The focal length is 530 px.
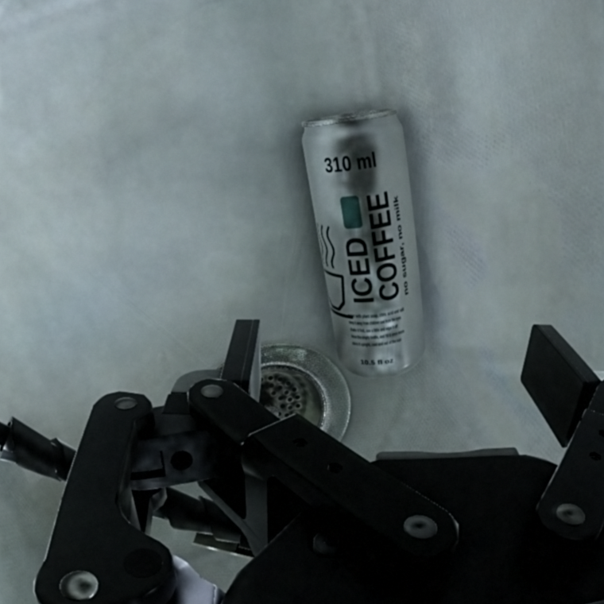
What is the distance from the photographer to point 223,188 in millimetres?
306

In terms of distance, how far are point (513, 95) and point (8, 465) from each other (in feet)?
1.213

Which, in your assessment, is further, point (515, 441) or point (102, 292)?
point (102, 292)

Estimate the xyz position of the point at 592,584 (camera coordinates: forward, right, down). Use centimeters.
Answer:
(6.6, 4.6, 4.4)

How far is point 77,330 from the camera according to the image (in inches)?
12.04

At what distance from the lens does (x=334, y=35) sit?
0.959 ft

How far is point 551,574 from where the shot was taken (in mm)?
69

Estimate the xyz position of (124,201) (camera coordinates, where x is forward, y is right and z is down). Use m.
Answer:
(0.291, -0.103, -0.059)

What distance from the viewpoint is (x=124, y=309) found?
31.2 centimetres

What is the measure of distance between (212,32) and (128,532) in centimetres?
27.8

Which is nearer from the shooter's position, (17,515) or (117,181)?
(117,181)

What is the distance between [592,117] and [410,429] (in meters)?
0.275

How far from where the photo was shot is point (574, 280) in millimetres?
196

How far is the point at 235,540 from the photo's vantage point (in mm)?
139

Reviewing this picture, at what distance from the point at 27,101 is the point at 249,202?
0.147m

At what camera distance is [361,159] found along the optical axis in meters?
0.264

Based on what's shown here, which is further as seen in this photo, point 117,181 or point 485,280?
point 117,181
